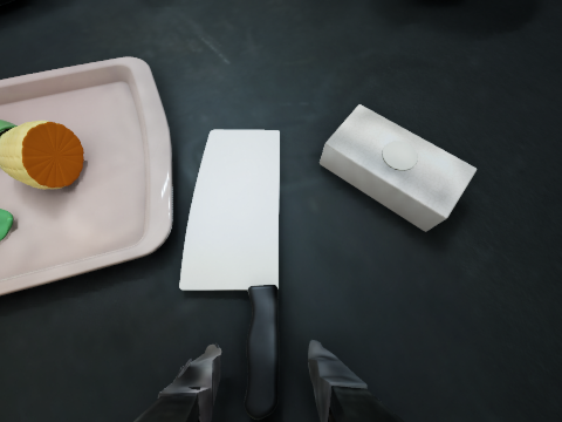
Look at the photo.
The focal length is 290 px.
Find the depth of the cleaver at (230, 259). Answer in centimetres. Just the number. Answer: 14.9
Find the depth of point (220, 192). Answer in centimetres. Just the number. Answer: 16.6
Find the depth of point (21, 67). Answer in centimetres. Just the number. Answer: 20.5
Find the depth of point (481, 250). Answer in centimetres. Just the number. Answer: 16.4
